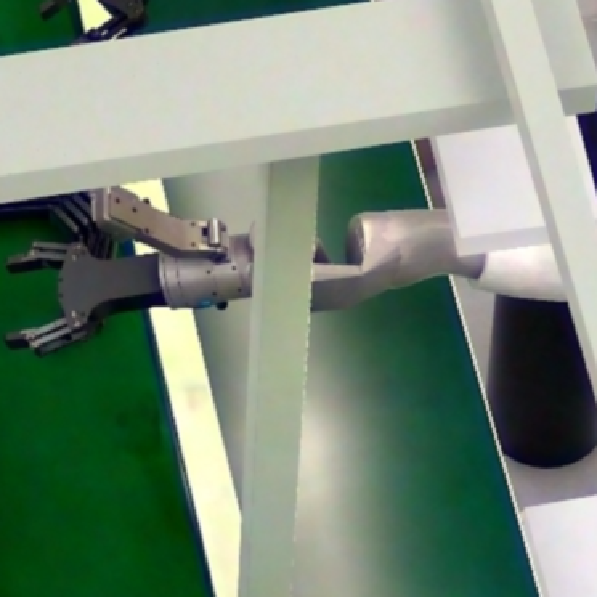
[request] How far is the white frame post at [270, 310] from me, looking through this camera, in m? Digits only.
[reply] 3.72
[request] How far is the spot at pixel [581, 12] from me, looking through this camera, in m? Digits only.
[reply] 4.18
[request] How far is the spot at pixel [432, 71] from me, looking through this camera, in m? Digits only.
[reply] 3.46
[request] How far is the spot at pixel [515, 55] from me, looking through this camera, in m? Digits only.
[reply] 3.43
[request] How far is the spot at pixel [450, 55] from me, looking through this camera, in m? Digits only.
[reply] 3.47
